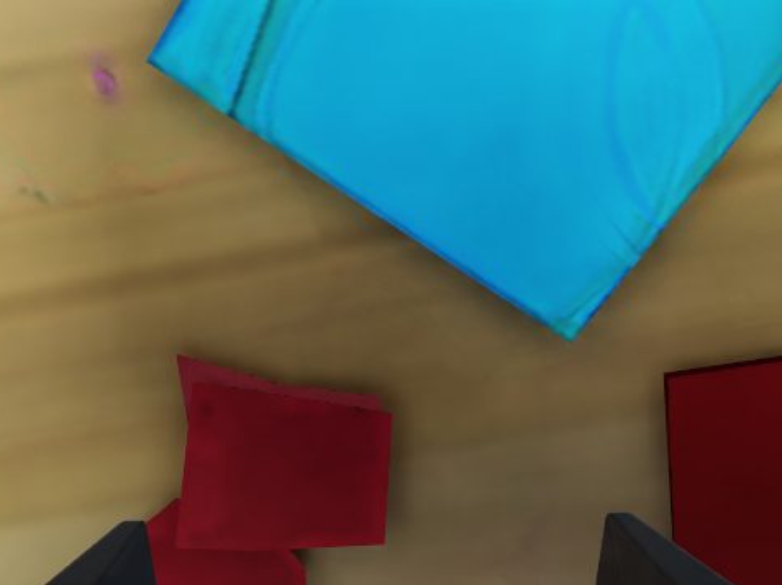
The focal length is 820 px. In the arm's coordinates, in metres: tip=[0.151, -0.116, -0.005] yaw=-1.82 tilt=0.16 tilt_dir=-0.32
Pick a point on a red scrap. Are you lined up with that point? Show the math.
Red scrap: pixel (241, 498)
Where the gripper would land: (364, 385)
Offset right in the image ≈ -0.025 m
Offset up in the image ≈ -0.023 m
Image right, in the arm's axes = (cos(yaw), sin(yaw)) = (cos(-1.82), sin(-1.82)) = (-0.247, -0.969)
Image up, in the arm's axes = (-sin(yaw), cos(yaw)) = (0.969, -0.247)
Move = offset right × image right + offset up × image up = -0.025 × (-0.247, -0.969) + (-0.023) × (0.969, -0.247) = (-0.016, 0.030) m
New position = tip + move = (0.151, -0.116) + (-0.016, 0.030) = (0.135, -0.086) m
Length of the move = √((-0.016)² + 0.030²) = 0.034 m
Lined up (within 0.02 m)? 0.034 ≥ 0.02, so no
